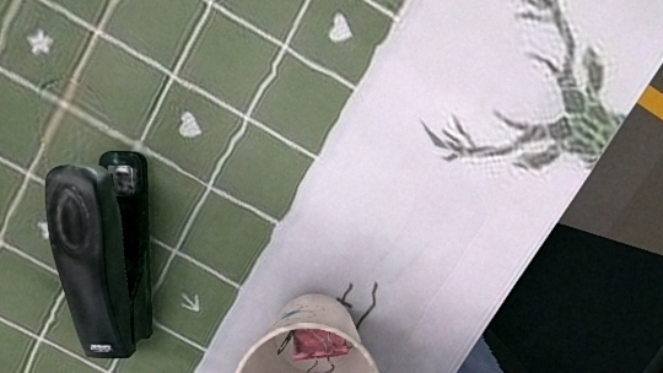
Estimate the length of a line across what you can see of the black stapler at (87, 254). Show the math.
True span ≈ 5.7 cm
Endpoints: (53, 256), (150, 253)
Span in pixels = √((150 - 53)² + (256 - 253)²) = 97 px
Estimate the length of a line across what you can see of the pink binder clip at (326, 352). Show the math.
True span ≈ 3.3 cm
Endpoints: (293, 352), (347, 352)
Span in pixels = 347 - 293 = 54 px
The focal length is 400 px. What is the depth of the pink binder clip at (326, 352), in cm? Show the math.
Distance from the camera = focal length × true span / span in pixels = 400 × 3.3 / 54 = 24.4 cm
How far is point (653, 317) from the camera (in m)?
0.285
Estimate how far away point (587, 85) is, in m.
0.244
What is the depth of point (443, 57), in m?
0.241
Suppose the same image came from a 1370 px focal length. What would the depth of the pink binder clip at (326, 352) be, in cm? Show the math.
Distance from the camera = focal length × true span / span in pixels = 1370 × 3.3 / 54 = 83.7 cm
